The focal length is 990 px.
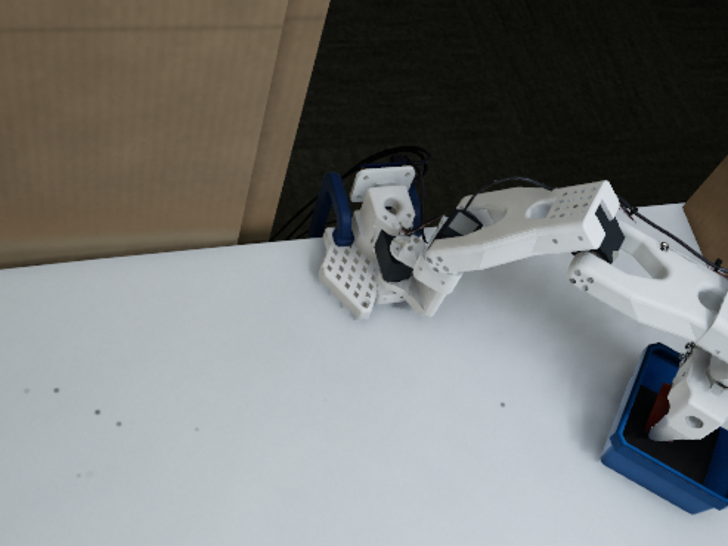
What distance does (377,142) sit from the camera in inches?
76.30

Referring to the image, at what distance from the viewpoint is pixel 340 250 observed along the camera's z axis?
0.857 m

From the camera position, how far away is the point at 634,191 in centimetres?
202.5

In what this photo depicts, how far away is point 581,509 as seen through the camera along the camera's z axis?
0.798 m

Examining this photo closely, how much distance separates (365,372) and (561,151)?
132.6cm

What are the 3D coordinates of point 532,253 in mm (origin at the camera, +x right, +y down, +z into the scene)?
(119, -14, 696)

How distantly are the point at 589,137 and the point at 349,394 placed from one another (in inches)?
55.64

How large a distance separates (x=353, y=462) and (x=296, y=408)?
6.3 centimetres

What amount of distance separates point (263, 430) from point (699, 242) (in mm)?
485

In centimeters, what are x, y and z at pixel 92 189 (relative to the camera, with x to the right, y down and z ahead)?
(-20.1, -6.2, 75.6)

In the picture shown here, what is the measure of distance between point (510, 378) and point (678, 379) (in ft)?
0.521

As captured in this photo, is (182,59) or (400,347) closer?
(182,59)

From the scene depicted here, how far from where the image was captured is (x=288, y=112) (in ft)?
2.451

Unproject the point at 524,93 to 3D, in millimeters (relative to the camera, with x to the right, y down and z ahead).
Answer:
(344, -381, 2102)

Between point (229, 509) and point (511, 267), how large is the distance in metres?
0.344

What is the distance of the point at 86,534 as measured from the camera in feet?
2.318

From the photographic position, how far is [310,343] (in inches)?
32.49

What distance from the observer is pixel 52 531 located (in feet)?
2.306

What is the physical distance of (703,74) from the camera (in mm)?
2271
